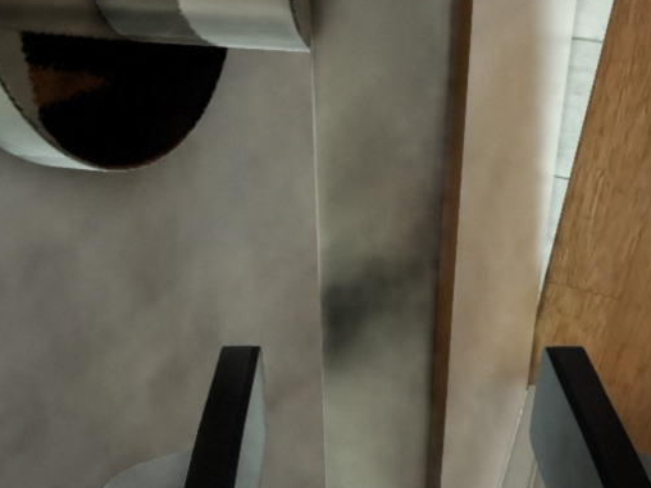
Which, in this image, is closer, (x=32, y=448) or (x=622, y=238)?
(x=32, y=448)

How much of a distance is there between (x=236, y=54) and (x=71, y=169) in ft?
0.198

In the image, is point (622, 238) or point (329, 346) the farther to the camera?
point (622, 238)

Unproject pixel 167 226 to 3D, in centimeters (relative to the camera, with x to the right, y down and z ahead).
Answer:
(-3.4, -0.4, 15.8)

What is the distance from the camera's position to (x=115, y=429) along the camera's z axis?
0.499 ft

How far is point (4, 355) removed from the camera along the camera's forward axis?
0.396ft

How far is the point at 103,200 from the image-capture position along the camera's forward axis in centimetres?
13.7

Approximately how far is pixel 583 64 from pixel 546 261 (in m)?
0.309

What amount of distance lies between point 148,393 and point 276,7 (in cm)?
9.6

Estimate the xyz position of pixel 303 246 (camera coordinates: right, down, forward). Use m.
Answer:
(-0.007, 0.001, 0.229)

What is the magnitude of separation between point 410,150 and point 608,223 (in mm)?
1031

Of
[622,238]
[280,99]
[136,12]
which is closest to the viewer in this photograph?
[136,12]

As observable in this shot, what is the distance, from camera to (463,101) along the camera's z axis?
4.26 inches

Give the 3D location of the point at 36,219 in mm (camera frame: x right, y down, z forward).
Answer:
(-48, -4, 122)

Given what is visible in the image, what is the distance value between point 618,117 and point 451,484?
624mm

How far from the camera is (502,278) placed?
68.9 cm

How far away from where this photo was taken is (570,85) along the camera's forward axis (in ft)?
3.262

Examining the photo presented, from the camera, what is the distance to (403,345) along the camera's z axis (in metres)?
0.122

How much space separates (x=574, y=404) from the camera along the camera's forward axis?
0.361 feet

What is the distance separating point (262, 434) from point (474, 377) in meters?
0.518

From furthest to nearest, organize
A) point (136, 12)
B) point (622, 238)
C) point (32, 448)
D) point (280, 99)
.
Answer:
point (622, 238) → point (280, 99) → point (32, 448) → point (136, 12)

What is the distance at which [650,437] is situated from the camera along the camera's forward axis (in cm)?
116.9

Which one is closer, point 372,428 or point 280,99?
point 372,428
